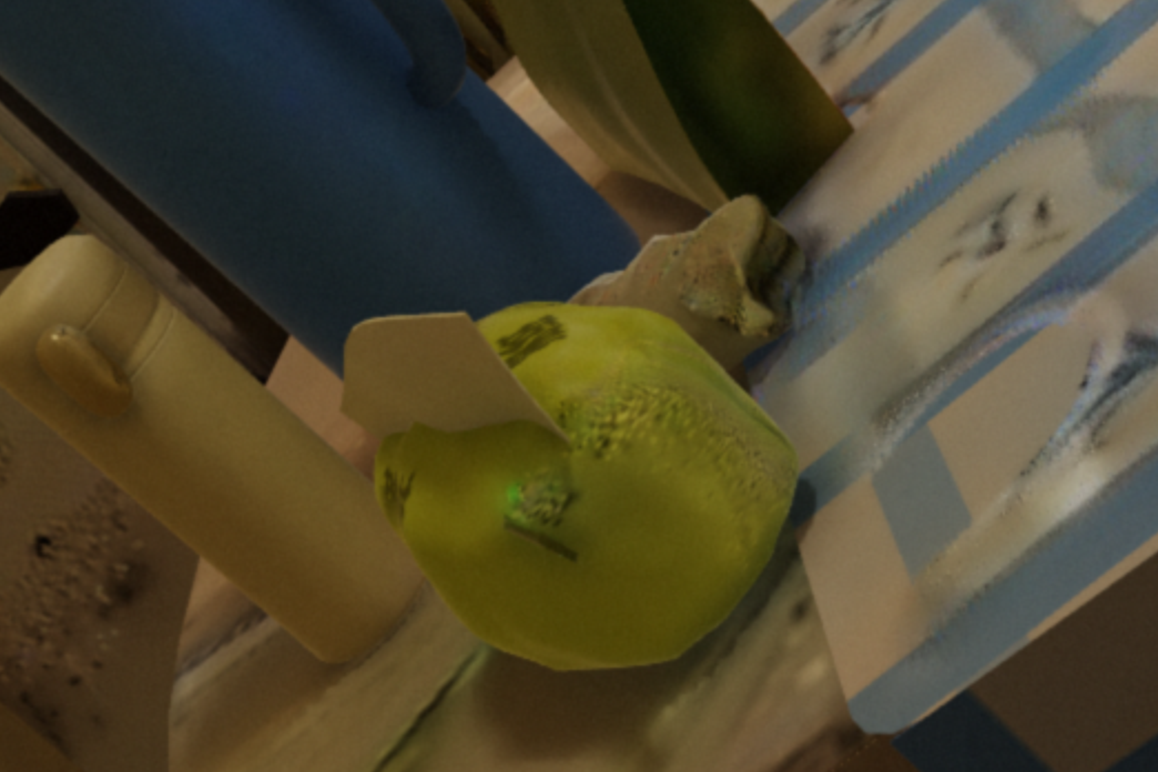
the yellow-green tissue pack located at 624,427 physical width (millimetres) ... 138
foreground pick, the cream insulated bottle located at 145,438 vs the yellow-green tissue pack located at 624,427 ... yellow-green tissue pack
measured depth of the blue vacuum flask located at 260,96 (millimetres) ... 923
